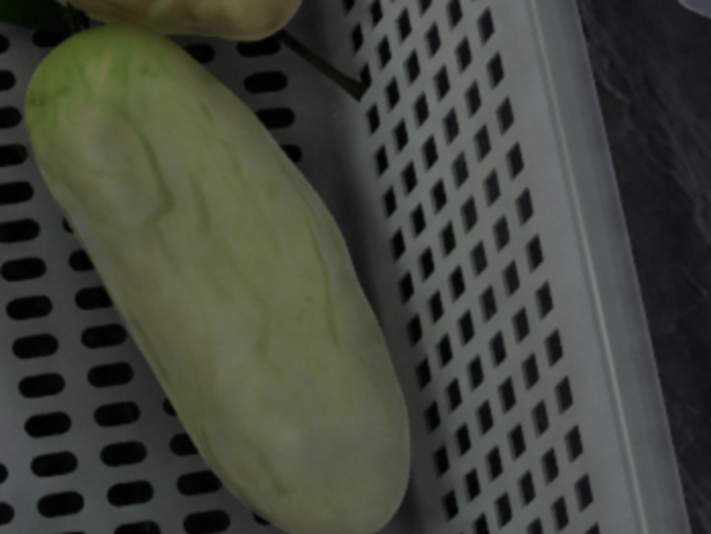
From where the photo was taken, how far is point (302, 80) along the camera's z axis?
33.08 inches

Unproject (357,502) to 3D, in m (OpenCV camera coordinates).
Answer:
(0.000, 0.051, 0.767)

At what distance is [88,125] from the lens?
792mm

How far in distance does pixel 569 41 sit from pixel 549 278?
4.9 cm

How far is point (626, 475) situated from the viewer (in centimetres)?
70.5

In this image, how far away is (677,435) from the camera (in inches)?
32.38

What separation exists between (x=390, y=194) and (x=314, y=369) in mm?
82

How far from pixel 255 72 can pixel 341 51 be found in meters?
0.021

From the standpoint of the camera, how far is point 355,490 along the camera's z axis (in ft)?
2.513

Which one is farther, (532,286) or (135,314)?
(135,314)

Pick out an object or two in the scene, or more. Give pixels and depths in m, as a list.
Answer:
- white plastic basket [561,164]: 0.728 m
- pale elongated vegetable [216,257]: 0.781 m

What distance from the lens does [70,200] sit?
0.796 meters

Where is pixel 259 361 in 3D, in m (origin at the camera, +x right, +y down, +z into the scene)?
(-0.021, 0.021, 0.772)

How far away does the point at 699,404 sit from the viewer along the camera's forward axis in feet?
2.708

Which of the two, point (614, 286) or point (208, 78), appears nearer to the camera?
point (614, 286)

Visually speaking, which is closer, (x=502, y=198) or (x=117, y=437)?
(x=502, y=198)

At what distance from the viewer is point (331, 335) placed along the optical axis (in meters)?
0.775

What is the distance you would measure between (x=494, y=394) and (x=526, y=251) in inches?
1.44
